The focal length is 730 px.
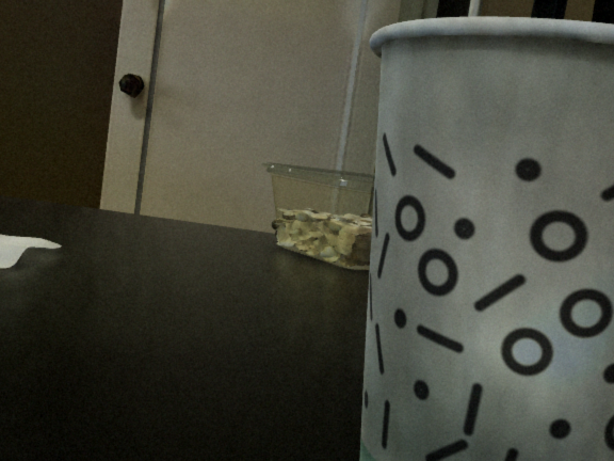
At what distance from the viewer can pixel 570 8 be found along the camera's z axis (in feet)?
3.202

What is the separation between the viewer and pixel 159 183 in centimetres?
220.4

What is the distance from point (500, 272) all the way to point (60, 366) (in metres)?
0.172

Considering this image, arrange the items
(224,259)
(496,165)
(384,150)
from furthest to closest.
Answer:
(224,259)
(384,150)
(496,165)

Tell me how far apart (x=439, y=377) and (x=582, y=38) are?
0.067 m

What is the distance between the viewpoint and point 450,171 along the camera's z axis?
0.137m

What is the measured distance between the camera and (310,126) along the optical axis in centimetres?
222.1

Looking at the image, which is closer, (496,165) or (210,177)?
(496,165)

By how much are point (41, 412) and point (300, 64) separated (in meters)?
2.062

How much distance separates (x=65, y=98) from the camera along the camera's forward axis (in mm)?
2194

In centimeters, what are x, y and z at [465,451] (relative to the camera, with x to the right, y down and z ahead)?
(3.1, 4.3, 14.2)

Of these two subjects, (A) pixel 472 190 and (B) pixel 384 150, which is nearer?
(A) pixel 472 190

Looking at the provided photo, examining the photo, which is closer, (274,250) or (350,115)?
(274,250)

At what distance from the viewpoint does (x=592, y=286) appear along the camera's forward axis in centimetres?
13.0

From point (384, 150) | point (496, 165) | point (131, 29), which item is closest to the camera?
point (496, 165)

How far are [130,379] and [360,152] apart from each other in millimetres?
2017

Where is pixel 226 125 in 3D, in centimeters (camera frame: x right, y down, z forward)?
(-24.4, -31.8, 219.9)

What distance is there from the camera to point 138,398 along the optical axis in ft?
0.760

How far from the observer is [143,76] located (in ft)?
7.047

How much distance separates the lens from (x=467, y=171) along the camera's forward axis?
0.135 metres

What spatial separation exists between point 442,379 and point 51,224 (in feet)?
1.543

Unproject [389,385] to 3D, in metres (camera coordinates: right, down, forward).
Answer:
(0.017, 0.033, 0.154)

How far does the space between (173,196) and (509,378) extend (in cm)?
212.8
